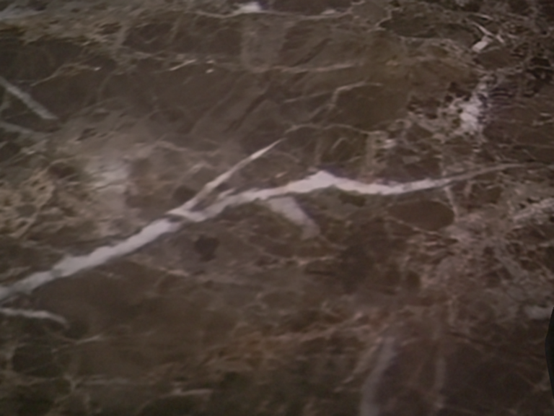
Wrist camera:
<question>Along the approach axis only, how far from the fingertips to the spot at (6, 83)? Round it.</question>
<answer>About 6 inches, forward only.</answer>
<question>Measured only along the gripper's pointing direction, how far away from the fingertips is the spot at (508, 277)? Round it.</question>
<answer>It's 3 inches.</answer>
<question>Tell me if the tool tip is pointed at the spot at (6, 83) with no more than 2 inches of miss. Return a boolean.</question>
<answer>false</answer>
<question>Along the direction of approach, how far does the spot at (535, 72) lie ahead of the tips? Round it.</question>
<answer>7 inches from the fingertips.</answer>
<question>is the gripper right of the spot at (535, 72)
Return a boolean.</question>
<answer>false</answer>
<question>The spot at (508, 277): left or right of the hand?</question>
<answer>The spot at (508, 277)? right.</answer>
